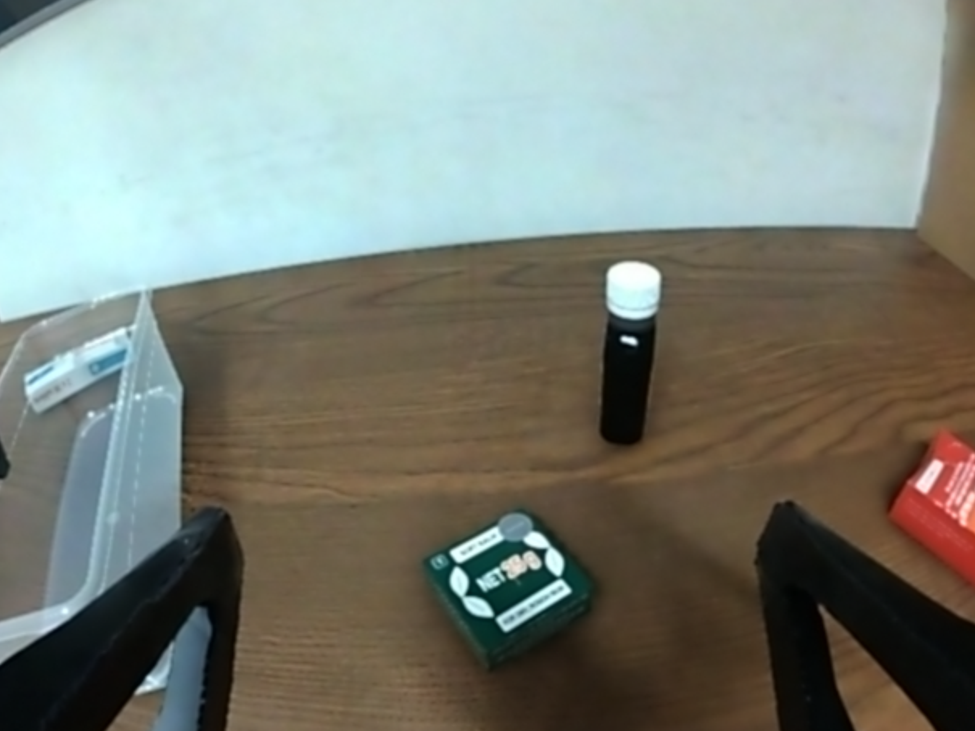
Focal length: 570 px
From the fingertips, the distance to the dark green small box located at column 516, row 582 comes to 18 cm.
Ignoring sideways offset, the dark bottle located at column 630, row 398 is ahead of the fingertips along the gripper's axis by 20 cm.
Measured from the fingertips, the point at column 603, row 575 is 22 cm away.
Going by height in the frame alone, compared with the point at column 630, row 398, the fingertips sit lower.
